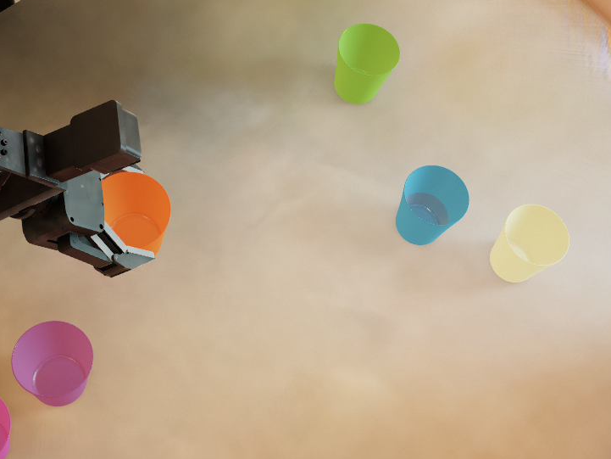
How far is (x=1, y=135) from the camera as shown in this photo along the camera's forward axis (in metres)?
0.70

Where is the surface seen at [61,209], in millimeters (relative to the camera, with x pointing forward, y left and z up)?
(766, 206, 17)

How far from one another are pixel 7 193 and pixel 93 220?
0.07 metres

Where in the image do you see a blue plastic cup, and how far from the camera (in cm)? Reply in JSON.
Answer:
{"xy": [430, 186], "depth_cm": 110.4}

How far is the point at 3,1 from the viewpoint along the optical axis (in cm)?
121.0

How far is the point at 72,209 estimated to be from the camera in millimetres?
770

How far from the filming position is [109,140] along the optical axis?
69.6cm

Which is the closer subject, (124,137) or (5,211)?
(124,137)

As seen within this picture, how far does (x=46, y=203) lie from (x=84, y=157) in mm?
84

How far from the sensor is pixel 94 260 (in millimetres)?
812

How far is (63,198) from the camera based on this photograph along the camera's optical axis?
0.77 meters

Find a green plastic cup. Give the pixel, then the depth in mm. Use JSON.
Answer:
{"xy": [370, 58], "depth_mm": 1188}

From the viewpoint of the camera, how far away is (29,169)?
0.71 metres

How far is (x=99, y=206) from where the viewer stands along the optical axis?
0.80 metres

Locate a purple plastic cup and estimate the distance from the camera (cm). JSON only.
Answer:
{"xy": [63, 372], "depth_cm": 98.1}

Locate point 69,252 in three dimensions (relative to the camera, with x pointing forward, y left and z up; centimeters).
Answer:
(79.2, 20.6, -2.0)

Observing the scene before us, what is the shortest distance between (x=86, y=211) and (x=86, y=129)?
0.324 ft

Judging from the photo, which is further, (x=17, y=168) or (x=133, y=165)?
(x=133, y=165)

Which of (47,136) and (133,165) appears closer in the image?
(47,136)

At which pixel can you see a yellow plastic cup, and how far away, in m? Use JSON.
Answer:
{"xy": [524, 243], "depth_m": 1.133}

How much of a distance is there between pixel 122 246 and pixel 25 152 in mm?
150
